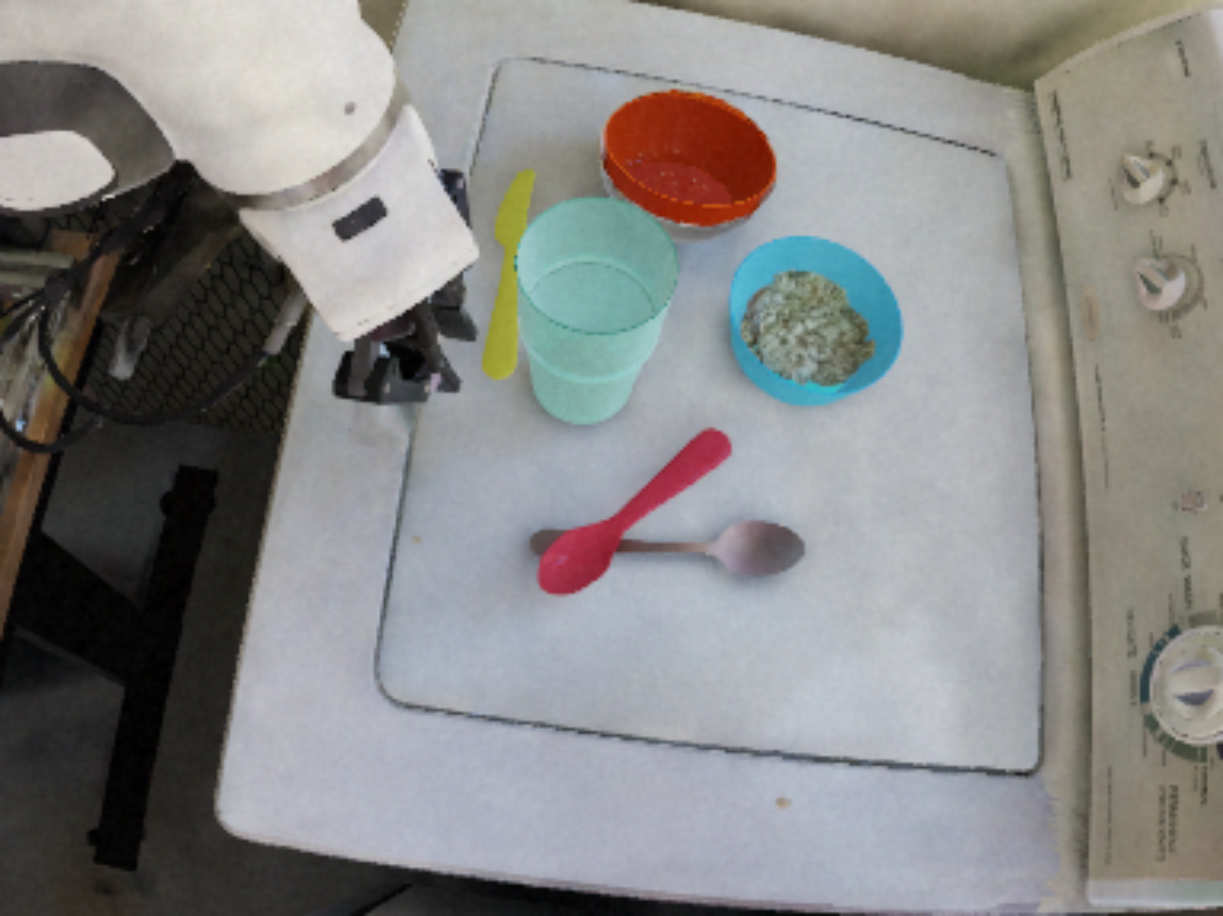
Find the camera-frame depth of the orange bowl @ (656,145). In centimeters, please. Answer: ~70 cm
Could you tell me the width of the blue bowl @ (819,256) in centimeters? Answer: ~12 cm
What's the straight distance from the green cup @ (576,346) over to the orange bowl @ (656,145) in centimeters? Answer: ~26 cm
